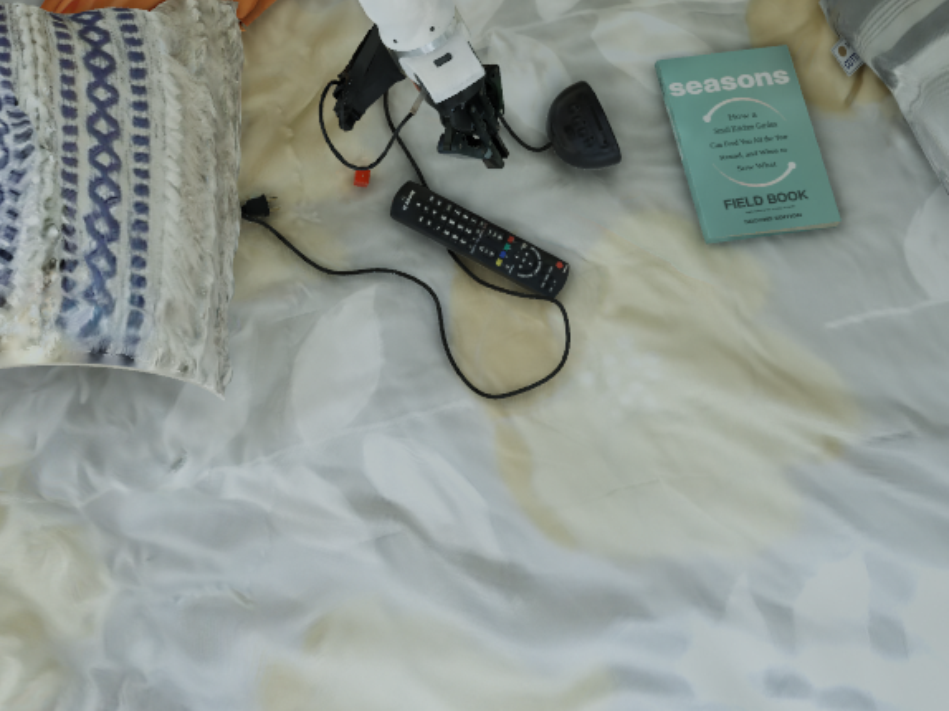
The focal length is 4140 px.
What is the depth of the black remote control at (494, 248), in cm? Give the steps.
True size ≈ 21.5 cm
Endpoints: (395, 196), (563, 285)
Size in pixels = √((563 − 395)² + (285 − 196)²) = 190 px
Depth = focal length × true size / size in pixels = 4140 × 21.5 / 190 = 468.5 cm
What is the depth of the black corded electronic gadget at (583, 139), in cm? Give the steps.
True size ≈ 9.7 cm
Endpoints: (560, 92), (597, 168)
Size in pixels = √((597 − 560)² + (168 − 92)²) = 85 px
Depth = focal length × true size / size in pixels = 4140 × 9.7 / 85 = 472.4 cm
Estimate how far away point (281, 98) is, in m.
4.751
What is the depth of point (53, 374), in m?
4.565
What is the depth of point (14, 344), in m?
4.426
